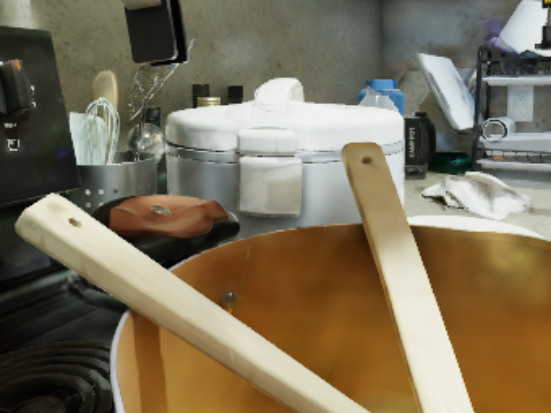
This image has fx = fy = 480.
How far is the white cloth seen at <469, 187> away from the wooden spatula seen at <396, 258>? Reply in plain English.
Answer:
That's roughly 83.5 cm.
How far is the wooden utensil seen at <115, 266> from where the picture was taken? Reply in plain English.
Answer:
Estimated at 17.6 cm.
Going by depth from the camera, is the white cloth seen at <469, 187> the nearer one relative to the chopping board seen at <441, 72>? Yes or no?
Answer:
yes
The surface at <133, 297> is it farther from camera than the wooden spatula seen at <396, 258>? Yes or no?
Answer:
no
Depth check: is the surface at <81, 284> in front of the surface at <431, 400> from the camera's point of view? Yes or no?
Answer:
no
What's the depth to the surface at <46, 313>? Reply in plain English.
Answer:
Roughly 50.1 cm from the viewpoint.
Is it the surface at <38, 33> or the surface at <381, 203> that's farther from the camera? Reply in plain English.
Answer:
I'd go with the surface at <38, 33>.
